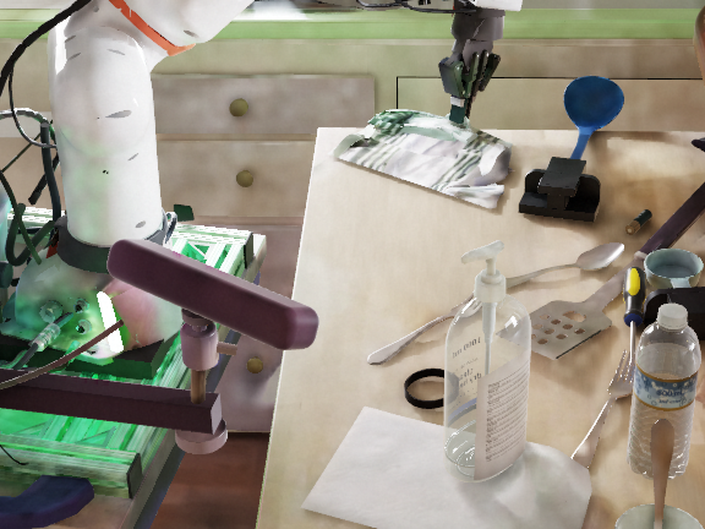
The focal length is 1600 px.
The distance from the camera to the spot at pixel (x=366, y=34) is 2.66 metres.
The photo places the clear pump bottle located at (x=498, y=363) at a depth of 1.58 metres.
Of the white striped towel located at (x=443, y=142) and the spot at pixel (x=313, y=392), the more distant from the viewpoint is the white striped towel located at (x=443, y=142).
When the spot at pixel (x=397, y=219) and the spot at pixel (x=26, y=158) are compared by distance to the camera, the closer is the spot at pixel (x=397, y=219).
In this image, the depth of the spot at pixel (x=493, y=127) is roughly 2.79 metres.
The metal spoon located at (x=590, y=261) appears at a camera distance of 2.01 metres.
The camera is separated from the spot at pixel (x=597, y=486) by 1.66 metres.
